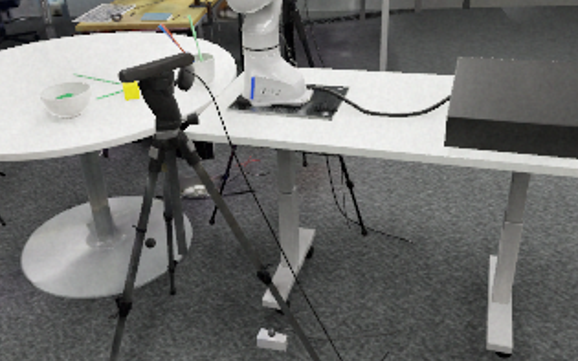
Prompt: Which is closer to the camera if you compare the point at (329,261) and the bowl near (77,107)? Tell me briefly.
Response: The bowl near (77,107).

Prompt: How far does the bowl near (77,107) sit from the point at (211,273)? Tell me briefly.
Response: roughly 0.86 meters

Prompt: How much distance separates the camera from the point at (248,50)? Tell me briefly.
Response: Approximately 1.81 meters.

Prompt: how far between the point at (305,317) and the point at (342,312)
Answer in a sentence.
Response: I get 0.13 meters.

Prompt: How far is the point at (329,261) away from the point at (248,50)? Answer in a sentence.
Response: I'd say 0.95 meters.

